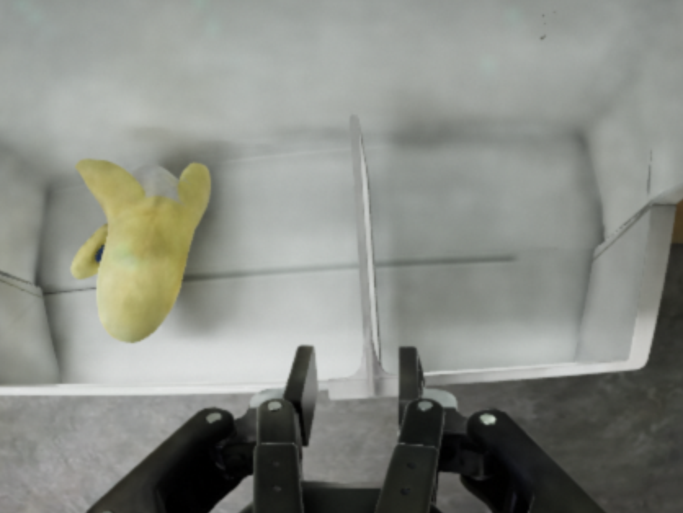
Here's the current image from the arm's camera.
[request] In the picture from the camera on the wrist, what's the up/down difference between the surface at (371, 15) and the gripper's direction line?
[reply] 14.2cm up in the wrist view.
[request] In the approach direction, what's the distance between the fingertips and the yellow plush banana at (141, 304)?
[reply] The yellow plush banana at (141, 304) is 7.0cm ahead.
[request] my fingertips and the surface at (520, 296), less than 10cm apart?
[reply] no
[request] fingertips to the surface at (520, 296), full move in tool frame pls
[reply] In the gripper's own frame, the offset from the fingertips to the surface at (520, 296) is 9.8cm to the right, 2.4cm down and 12.3cm forward.
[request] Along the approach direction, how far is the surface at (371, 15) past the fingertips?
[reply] Looks like 8.8cm.
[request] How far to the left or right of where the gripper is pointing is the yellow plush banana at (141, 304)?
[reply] Roughly 12.9cm to the left for the yellow plush banana at (141, 304).
